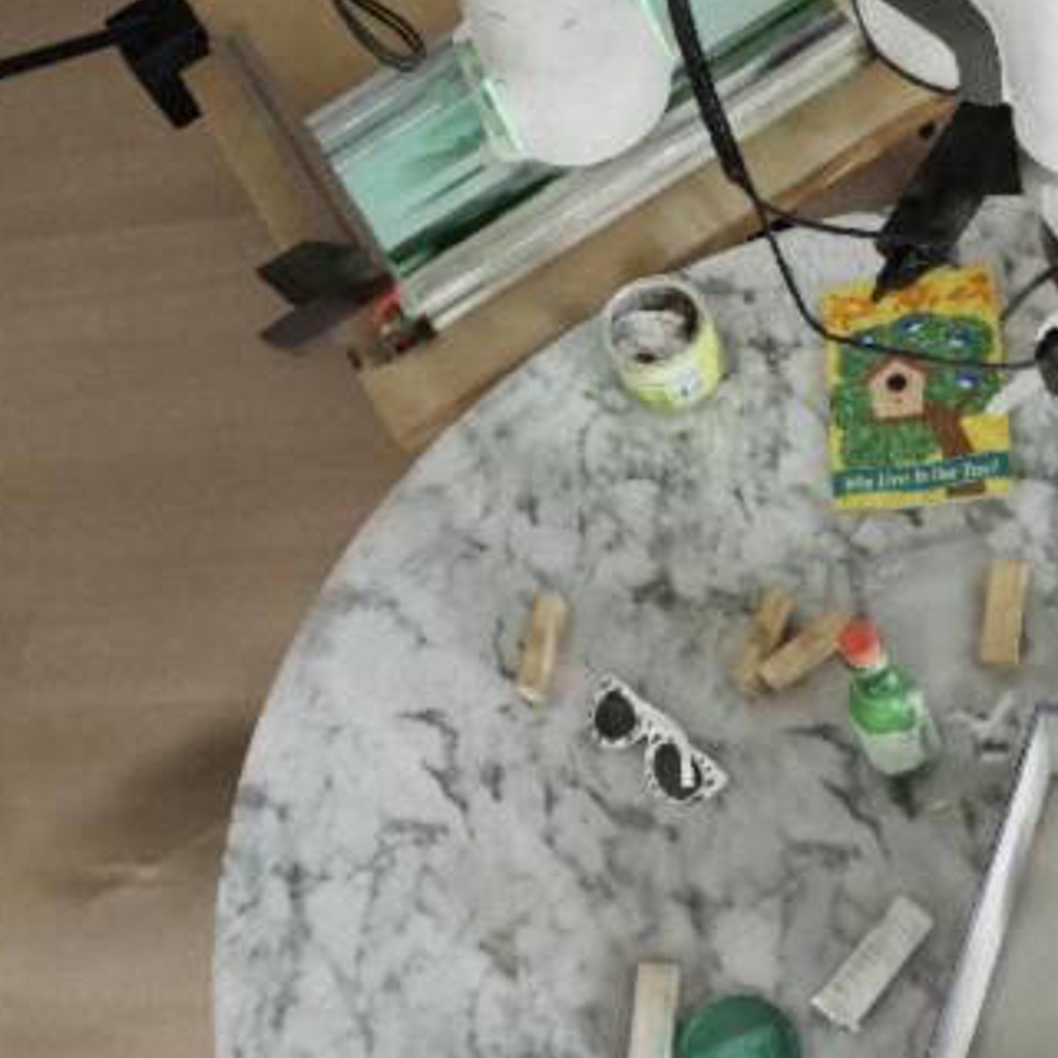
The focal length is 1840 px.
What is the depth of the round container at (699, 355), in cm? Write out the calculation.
Actual size ≈ 10.4 cm
Edge pixels: (632, 281), (693, 403)
Apparent size = √((693 − 632)² + (403 − 281)²) = 136 px
Depth = focal length × actual size / apparent size = 1840 × 10.4 / 136 = 140.7 cm
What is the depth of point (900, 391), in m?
1.372
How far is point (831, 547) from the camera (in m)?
1.338
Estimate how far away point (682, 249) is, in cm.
152.4
